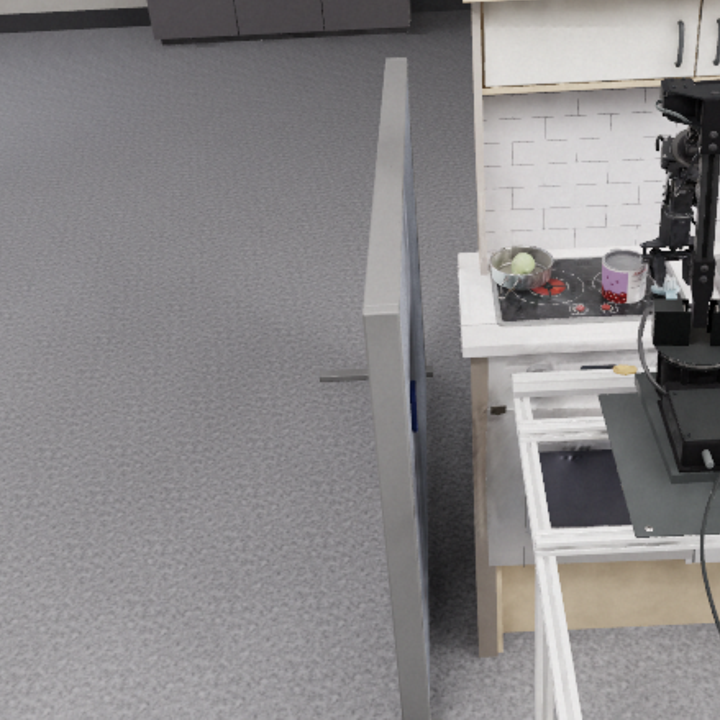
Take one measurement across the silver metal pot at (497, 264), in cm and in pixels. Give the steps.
Real size ≈ 9.9 cm
Edges: (492, 277), (552, 256)
Size in pixels = sqrt((552 - 492)^2 + (277 - 256)^2) = 64 px
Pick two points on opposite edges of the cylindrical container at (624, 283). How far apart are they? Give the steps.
Real size ≈ 6.2 cm
Edges: (602, 282), (645, 284)
Size in pixels = sqrt((645 - 602)^2 + (284 - 282)^2) = 43 px
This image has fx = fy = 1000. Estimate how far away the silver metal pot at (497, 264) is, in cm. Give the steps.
Distance from the camera = focal length * real size / size in pixels = 1000 * 9.9 / 64 = 154.7 cm
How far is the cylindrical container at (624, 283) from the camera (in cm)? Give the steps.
Distance from the camera = focal length * real size / size in pixels = 1000 * 6.2 / 43 = 144.2 cm
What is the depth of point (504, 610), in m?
1.74
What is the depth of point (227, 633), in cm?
179.0
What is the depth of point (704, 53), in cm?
139.1
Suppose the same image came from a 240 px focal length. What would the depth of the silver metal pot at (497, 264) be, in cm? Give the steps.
Distance from the camera = focal length * real size / size in pixels = 240 * 9.9 / 64 = 37.1 cm
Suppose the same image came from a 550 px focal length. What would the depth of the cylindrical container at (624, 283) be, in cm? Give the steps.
Distance from the camera = focal length * real size / size in pixels = 550 * 6.2 / 43 = 79.3 cm
